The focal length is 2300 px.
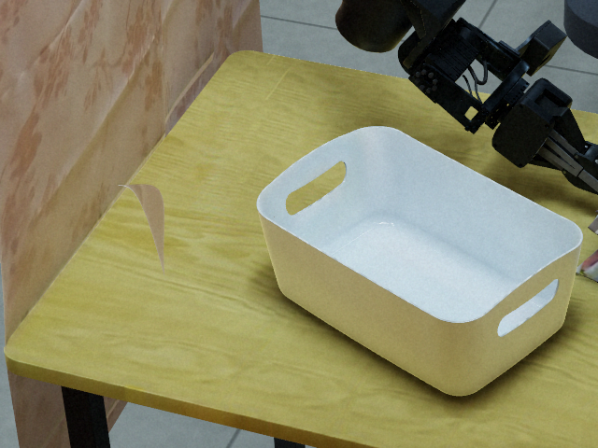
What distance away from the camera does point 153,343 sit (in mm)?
2367

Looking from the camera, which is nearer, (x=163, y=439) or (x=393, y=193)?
(x=393, y=193)

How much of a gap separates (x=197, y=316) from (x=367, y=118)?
39.0 centimetres

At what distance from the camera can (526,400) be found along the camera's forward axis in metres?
2.27

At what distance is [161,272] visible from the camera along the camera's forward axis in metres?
2.46

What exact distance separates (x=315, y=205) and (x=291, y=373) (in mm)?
205

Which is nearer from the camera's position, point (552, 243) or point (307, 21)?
point (552, 243)

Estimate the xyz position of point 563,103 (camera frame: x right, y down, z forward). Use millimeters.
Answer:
(282, -129, 2453)

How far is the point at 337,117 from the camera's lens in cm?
266.5

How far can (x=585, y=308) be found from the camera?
2374 mm

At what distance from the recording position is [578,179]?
97.06 inches

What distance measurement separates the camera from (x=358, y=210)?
248.0 centimetres

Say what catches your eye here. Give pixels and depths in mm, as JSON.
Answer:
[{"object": "white plastic bin", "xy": [503, 266], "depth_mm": 2401}]

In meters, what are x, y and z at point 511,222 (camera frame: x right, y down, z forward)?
(0.218, -0.001, 2.366)

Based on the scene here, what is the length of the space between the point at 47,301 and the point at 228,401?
0.26 meters

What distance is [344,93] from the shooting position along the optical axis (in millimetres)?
2702

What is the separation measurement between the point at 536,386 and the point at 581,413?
0.06 metres

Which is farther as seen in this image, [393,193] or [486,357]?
[393,193]
